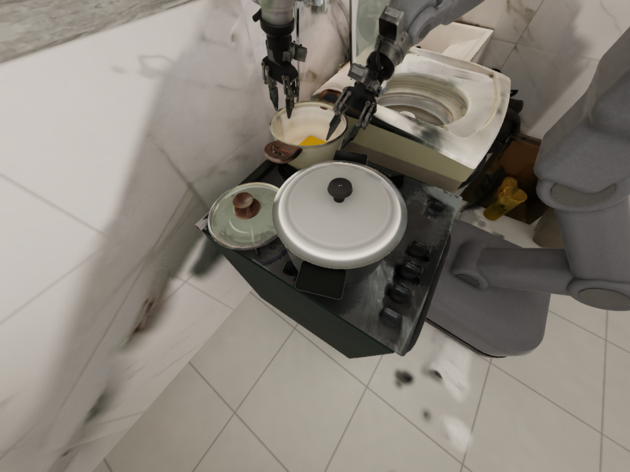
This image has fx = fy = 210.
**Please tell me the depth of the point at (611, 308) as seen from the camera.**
The point at (611, 308) sits about 0.681 m away.

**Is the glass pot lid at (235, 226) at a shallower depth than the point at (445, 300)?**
yes

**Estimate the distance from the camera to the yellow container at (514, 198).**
Approximately 1.380 m.

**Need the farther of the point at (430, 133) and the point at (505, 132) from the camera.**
I think the point at (505, 132).

